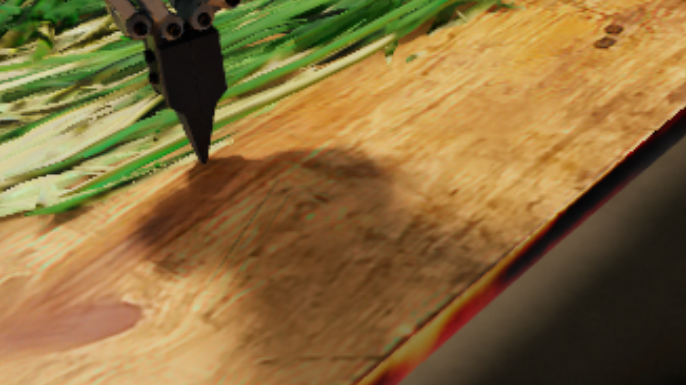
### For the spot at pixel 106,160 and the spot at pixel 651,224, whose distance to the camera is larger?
the spot at pixel 651,224

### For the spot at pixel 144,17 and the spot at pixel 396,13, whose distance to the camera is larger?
the spot at pixel 396,13

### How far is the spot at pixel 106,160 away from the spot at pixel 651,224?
1048 mm

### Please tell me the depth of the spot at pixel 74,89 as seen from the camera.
703 mm

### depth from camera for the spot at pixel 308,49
716 mm

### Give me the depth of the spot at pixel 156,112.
679 mm

